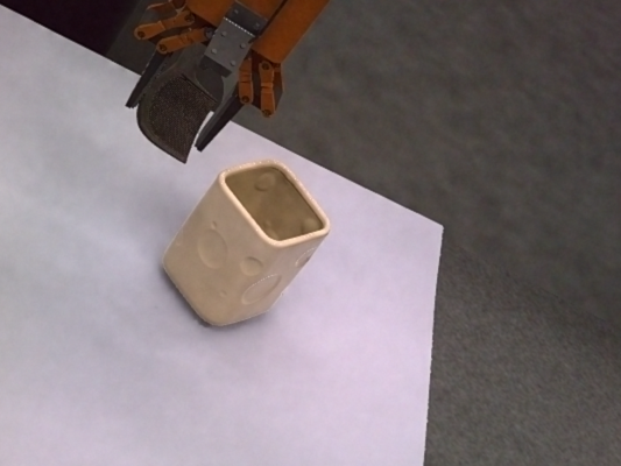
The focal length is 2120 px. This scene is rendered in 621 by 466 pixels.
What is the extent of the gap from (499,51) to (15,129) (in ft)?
6.154

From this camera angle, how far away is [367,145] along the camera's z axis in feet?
10.344

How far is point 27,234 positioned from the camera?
1.677 metres

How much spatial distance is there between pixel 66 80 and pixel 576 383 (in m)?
1.376

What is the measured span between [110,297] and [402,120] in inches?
63.42

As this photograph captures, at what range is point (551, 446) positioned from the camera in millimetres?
2900

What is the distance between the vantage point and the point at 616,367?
3103 mm

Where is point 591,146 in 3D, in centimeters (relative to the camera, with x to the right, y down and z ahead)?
(46.1, -14.3, 348.3)

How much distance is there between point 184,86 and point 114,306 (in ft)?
0.597

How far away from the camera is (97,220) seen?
173.1 cm

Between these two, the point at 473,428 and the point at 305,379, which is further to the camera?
the point at 473,428

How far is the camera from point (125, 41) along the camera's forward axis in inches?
91.28

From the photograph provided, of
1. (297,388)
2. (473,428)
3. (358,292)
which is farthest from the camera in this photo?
(473,428)

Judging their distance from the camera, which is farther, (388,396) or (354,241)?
(354,241)

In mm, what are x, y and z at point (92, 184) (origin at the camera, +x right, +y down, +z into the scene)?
(-180, -40, 1758)

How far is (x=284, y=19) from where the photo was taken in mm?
1515

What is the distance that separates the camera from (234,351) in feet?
5.609
